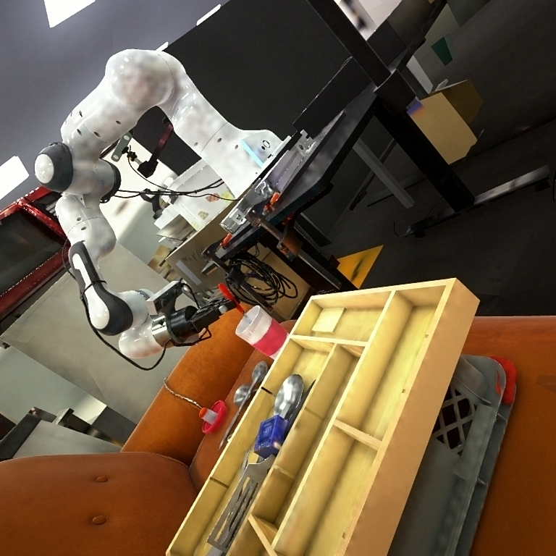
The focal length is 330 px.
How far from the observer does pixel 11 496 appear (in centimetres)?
63.0

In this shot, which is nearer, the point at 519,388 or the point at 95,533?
the point at 519,388

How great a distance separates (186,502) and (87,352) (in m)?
0.64

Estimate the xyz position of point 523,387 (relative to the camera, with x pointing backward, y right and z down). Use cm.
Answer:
(-38.4, 28.4, 12.7)

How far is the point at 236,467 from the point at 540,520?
0.38 m

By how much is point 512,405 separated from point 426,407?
0.15 meters

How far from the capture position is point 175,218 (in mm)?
2167

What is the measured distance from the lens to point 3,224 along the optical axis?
3.596 ft

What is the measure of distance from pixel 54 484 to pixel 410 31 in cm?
139.7

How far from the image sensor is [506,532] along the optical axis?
1.033 ft

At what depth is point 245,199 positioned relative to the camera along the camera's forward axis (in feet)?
3.03

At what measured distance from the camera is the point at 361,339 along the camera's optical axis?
468mm

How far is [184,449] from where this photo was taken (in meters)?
0.99

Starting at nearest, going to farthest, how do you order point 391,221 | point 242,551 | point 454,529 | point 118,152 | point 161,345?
point 454,529
point 242,551
point 161,345
point 118,152
point 391,221

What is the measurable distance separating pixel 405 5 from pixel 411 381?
1.10 metres

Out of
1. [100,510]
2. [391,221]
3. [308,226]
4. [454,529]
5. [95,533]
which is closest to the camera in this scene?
[454,529]

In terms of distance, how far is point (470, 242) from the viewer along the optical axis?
52.98 inches

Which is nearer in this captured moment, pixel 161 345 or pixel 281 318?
pixel 161 345

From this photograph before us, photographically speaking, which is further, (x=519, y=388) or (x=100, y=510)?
(x=100, y=510)

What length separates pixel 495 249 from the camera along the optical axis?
3.968ft

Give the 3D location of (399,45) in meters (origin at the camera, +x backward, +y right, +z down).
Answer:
(-0.884, 0.323, -0.618)

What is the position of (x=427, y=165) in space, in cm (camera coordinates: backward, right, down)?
(-135.8, 61.2, -46.1)

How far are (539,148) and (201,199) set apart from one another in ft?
5.18
